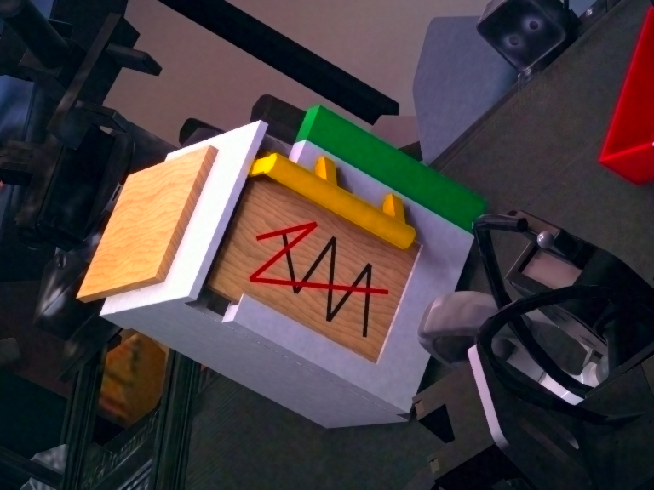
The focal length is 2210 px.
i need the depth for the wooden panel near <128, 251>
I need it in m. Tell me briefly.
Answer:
The wooden panel near <128, 251> sits about 1.37 m away.
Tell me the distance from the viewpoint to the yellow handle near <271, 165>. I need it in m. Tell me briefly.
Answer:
Depth: 1.27 m.
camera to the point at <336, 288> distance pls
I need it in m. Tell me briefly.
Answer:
1.31 m.
